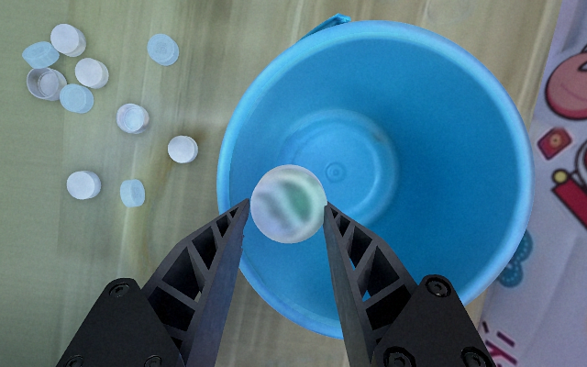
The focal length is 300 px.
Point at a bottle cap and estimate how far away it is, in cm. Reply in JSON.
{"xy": [282, 204], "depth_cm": 12.5}
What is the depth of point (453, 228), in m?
0.25
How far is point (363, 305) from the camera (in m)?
0.08
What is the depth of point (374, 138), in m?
0.36
